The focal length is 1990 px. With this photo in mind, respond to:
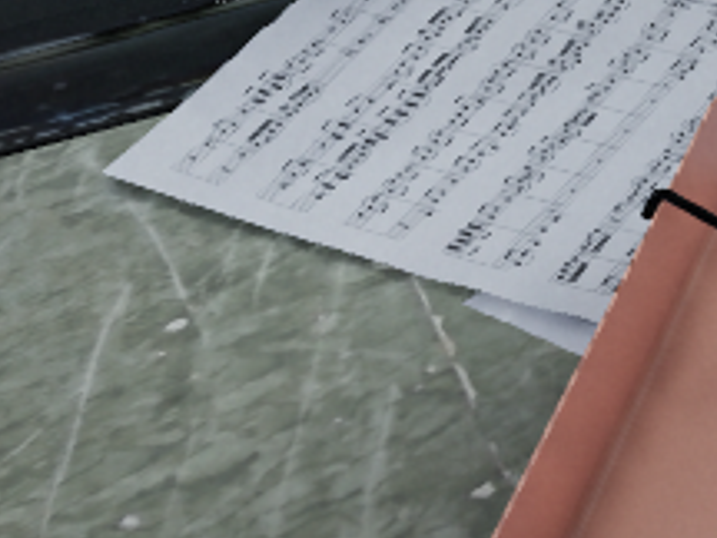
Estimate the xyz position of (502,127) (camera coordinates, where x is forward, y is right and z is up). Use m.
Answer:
(0.760, 0.055, 0.054)

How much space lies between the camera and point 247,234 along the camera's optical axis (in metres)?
0.732

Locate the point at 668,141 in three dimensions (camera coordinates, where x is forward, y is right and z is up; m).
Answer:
(0.737, 0.115, 0.047)

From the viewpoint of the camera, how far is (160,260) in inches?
28.64

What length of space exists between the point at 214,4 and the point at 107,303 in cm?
19.8

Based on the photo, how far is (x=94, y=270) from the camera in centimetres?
72.8

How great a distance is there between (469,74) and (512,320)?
5.98 inches

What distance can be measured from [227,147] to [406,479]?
0.200 metres

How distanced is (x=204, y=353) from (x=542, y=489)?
26.2 centimetres

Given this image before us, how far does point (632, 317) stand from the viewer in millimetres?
484

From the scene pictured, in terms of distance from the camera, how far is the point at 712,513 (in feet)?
1.498

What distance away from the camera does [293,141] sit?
77.1cm

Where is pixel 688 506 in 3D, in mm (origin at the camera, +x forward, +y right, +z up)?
(460, 77, -55)

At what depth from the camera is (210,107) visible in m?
0.792

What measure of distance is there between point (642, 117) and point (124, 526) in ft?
0.859

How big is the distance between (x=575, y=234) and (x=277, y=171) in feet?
0.407

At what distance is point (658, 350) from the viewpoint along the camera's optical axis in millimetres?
504

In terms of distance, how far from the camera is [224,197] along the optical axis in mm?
745
